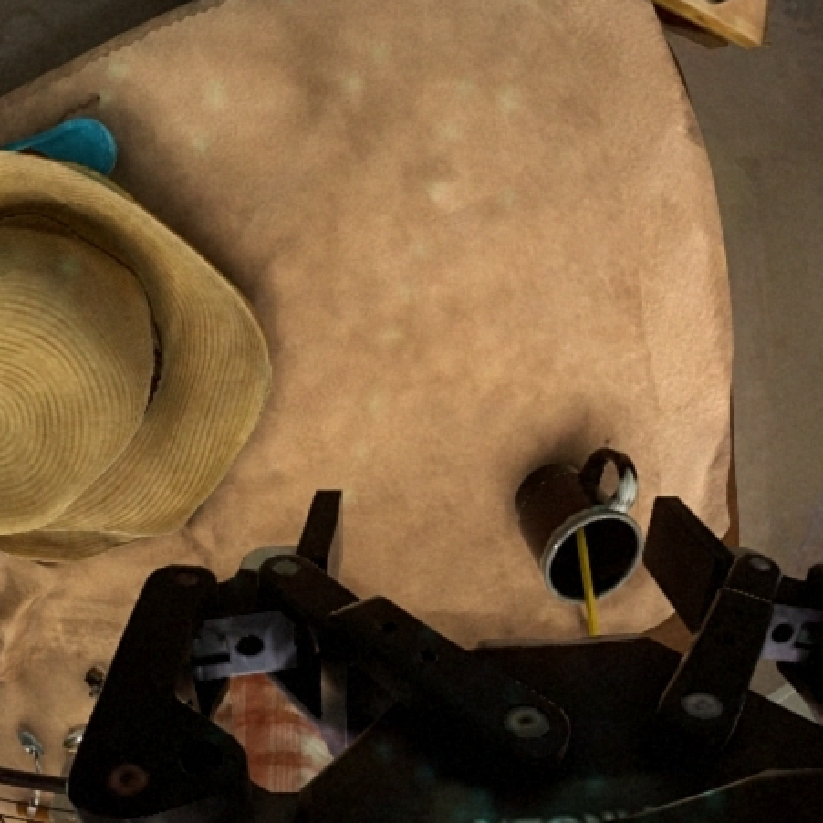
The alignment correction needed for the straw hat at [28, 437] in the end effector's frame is 21.7 centimetres left and 1.6 centimetres down.
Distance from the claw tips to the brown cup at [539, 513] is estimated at 24.8 centimetres.
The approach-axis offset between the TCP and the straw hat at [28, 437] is 10.1 centimetres.
